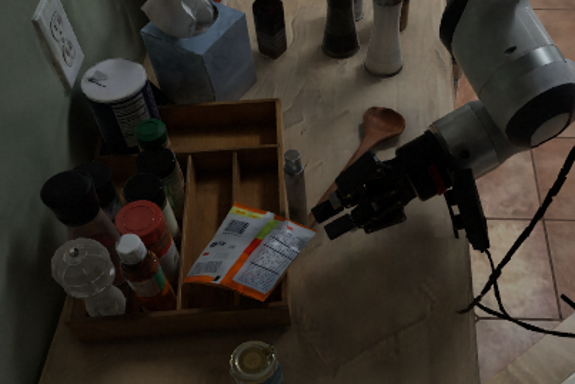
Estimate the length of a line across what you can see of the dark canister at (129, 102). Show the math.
True size ≈ 8.4 cm
Edges: (94, 118), (152, 93)
Apparent size = sqrt((152 - 94)^2 + (118 - 93)^2) = 63 px
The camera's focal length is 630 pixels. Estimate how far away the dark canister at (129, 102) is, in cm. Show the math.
Depth = focal length * true size / apparent size = 630 * 8.4 / 63 = 84.0 cm
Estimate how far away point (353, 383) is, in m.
0.761
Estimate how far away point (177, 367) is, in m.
0.774
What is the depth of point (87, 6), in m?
0.890
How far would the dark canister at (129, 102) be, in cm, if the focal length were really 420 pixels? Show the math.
Depth = focal length * true size / apparent size = 420 * 8.4 / 63 = 56.0 cm
